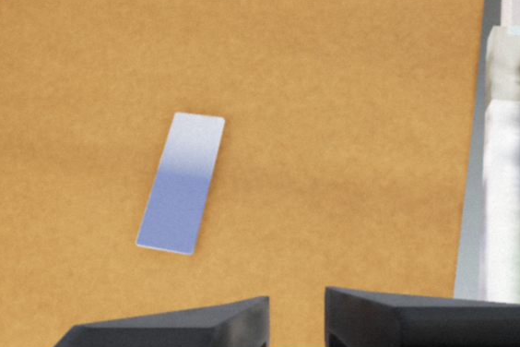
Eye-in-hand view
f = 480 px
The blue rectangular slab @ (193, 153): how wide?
Somewhere near 2.3 cm.
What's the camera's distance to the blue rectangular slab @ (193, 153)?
About 19.7 cm from the camera.
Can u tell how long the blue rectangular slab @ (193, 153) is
Best guess, 5.8 cm.
